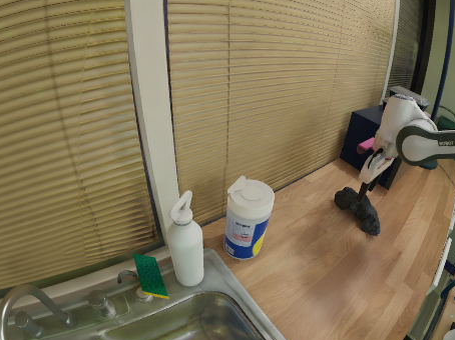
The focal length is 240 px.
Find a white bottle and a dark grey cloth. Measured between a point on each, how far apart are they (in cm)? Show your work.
White bottle: pixel (184, 266), depth ≈ 47.0 cm
Dark grey cloth: pixel (372, 223), depth ≈ 61.8 cm
Offset across the image ≈ 58.3 cm
Depth offset = 61.8 - 47.0 = 14.8 cm
Distance = √(offset across the image² + depth offset²) = √(58.3² + 14.8²) = 60.1 cm
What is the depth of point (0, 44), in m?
0.252
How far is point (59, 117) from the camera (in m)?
0.373
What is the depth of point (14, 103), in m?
0.311
